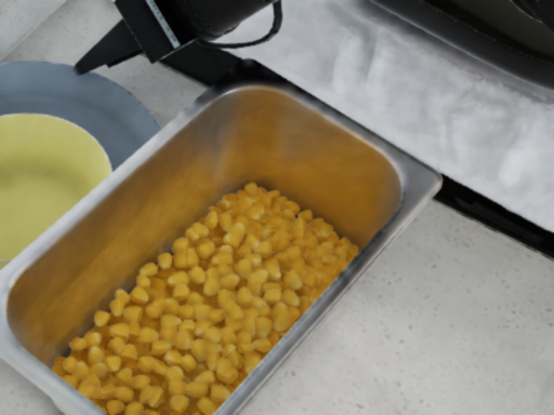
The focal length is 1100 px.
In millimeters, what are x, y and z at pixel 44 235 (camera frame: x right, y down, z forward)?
(-133, 16, 630)

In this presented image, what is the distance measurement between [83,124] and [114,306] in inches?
6.39

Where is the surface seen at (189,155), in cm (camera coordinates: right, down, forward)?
(-5.6, -3.4, 70.6)

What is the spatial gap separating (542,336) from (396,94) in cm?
22.1

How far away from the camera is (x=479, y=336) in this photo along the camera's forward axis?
2.376ft

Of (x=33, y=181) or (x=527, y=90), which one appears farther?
(x=527, y=90)

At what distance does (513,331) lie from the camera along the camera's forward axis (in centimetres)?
72.8

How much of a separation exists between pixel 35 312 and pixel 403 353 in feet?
0.773

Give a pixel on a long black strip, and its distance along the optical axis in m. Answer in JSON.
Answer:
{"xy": [490, 213], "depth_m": 0.779}

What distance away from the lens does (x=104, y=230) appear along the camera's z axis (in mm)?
665

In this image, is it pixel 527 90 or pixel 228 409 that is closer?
pixel 228 409

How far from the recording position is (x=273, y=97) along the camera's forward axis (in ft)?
2.343

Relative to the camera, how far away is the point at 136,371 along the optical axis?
67.3 centimetres

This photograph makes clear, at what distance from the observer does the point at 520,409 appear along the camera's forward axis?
0.695 meters

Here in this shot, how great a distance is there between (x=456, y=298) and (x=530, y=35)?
0.635ft

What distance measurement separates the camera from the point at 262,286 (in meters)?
0.711

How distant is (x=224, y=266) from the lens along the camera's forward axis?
0.717 metres

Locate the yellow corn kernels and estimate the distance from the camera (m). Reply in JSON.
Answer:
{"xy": [246, 279], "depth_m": 0.721}

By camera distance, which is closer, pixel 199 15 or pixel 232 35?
pixel 199 15
